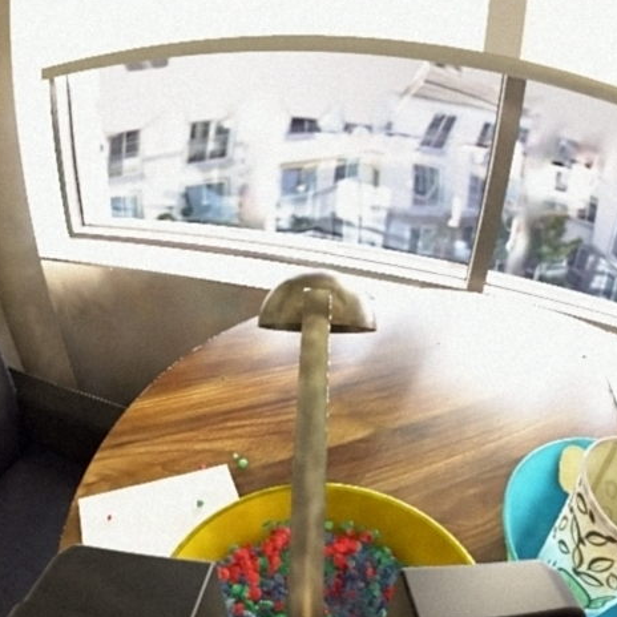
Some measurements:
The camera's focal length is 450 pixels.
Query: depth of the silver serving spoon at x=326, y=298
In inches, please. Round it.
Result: 8
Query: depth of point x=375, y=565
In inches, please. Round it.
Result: 9
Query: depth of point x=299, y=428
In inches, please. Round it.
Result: 7
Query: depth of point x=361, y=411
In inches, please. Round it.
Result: 16
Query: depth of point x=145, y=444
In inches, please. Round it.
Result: 14
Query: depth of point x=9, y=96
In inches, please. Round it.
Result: 40
